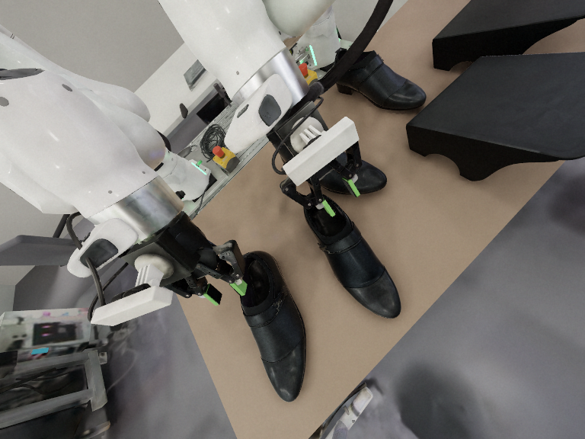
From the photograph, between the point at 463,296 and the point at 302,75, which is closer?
the point at 302,75

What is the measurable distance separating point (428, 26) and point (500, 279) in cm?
116.3

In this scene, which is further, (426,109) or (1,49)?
(426,109)

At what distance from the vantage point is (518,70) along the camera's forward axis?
35.7cm

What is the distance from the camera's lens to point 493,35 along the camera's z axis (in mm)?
405

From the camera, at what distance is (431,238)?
0.386 m

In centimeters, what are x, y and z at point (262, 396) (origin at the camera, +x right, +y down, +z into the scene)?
(-5.9, 35.0, 38.7)

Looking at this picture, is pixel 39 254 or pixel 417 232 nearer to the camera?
pixel 417 232

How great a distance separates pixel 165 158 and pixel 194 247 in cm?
56.6

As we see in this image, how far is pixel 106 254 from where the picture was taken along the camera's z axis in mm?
211

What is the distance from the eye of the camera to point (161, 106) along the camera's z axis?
43.02 inches

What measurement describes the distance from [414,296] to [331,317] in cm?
16.0

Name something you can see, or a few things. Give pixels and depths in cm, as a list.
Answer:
- black stand (511,128): 31.0 cm
- emergency stop button (226,156): 81.2 cm
- black shoe (372,72): 49.3 cm

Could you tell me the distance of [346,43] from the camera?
0.871 metres

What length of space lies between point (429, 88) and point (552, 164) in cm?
30.8

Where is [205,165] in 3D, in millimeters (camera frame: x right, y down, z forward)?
(-399, -249, 897)

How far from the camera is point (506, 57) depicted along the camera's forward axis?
38.5cm

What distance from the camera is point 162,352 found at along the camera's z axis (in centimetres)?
151.2
